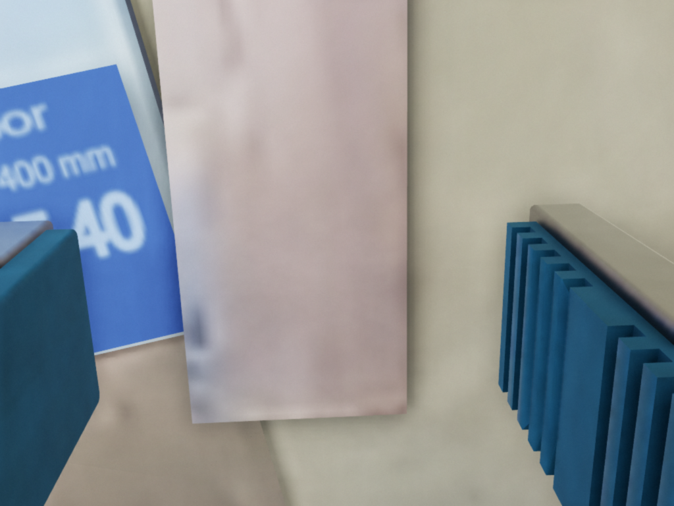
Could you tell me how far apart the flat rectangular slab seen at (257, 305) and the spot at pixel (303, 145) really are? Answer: 0.024 m.
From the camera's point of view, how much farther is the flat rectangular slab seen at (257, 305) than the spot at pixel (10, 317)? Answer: 0.042 m.
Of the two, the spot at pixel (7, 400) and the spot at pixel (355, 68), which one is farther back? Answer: The spot at pixel (355, 68).
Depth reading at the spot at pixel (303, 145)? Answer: 0.097 m.
